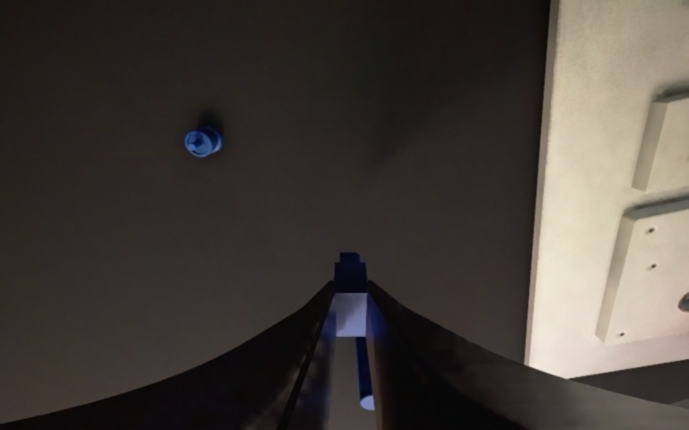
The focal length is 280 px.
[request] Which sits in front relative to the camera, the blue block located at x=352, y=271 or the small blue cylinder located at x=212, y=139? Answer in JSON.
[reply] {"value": "blue block"}
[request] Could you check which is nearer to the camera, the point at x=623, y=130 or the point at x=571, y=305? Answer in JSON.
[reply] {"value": "point at x=623, y=130"}
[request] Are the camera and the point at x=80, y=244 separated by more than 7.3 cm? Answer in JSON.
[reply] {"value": true}
